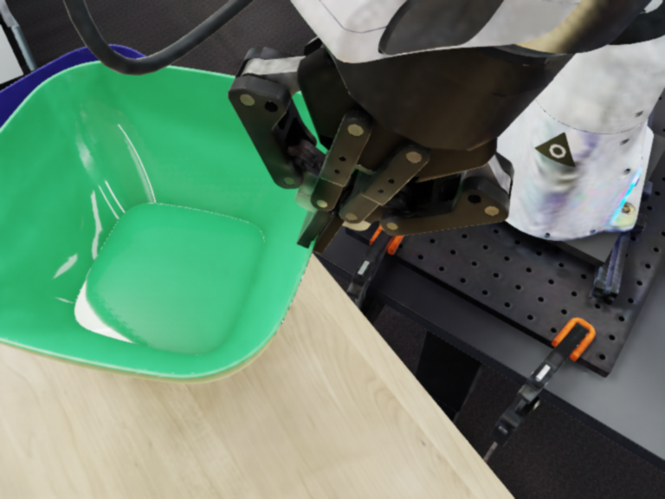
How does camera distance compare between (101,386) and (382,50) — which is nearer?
(382,50)

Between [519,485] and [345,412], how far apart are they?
0.974 meters

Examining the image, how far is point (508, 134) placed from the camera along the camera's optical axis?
0.679 m

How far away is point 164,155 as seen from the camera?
1.480 ft

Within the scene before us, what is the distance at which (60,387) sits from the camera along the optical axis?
0.527 meters

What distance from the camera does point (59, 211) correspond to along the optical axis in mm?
424

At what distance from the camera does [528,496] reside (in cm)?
134.6

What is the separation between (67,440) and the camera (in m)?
0.504

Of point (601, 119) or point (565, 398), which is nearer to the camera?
point (601, 119)

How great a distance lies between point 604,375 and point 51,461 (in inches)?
19.47

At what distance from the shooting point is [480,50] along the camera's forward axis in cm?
19.5

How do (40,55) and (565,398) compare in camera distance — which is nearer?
(565,398)

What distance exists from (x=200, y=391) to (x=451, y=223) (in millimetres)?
301

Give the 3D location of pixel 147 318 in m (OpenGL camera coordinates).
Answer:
(-0.111, -0.041, -0.409)

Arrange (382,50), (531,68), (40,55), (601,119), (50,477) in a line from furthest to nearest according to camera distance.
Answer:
(40,55) > (601,119) > (50,477) > (531,68) > (382,50)

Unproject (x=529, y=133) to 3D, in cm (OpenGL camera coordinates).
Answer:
(18.5, 10.9, -64.1)

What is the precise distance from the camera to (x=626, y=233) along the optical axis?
716 mm

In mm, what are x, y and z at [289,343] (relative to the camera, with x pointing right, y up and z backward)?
(-35, -76, -552)

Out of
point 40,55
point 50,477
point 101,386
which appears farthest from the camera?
point 40,55

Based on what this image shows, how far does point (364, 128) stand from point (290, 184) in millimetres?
57

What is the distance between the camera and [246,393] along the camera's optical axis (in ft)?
1.730

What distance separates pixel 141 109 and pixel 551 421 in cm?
123.5

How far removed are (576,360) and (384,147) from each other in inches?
18.65
